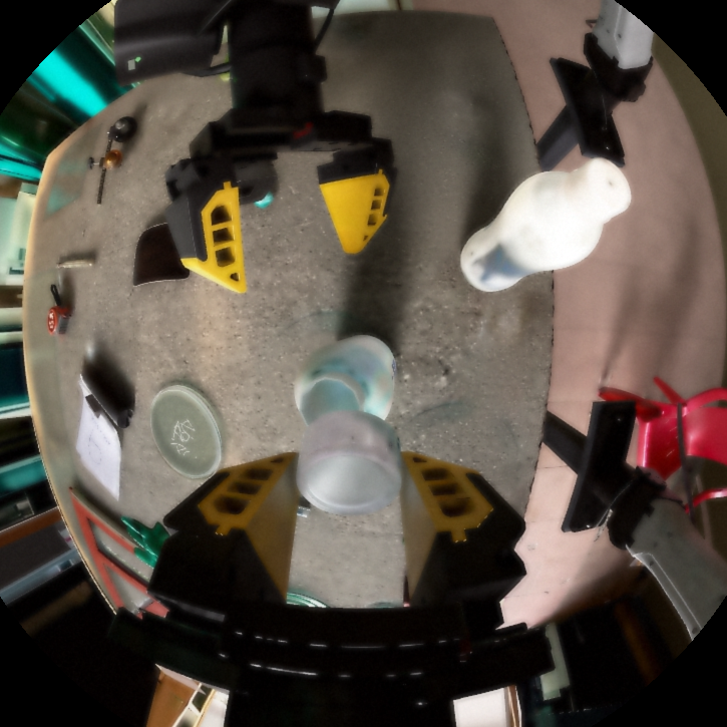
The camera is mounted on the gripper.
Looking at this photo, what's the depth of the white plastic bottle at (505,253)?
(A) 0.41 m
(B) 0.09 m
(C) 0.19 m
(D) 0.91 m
(C) 0.19 m
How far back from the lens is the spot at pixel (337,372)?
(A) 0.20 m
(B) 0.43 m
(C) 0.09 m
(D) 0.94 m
(A) 0.20 m
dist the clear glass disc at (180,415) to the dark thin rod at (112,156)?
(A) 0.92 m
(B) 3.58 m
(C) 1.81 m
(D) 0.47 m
(D) 0.47 m
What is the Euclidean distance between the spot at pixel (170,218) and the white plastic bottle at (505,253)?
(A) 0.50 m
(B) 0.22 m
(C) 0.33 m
(B) 0.22 m
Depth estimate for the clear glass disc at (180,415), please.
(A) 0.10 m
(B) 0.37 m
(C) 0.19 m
(B) 0.37 m
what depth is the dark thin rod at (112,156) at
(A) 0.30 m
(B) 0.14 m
(A) 0.30 m
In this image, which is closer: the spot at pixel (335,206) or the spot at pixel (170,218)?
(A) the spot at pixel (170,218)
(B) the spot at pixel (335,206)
(A) the spot at pixel (170,218)
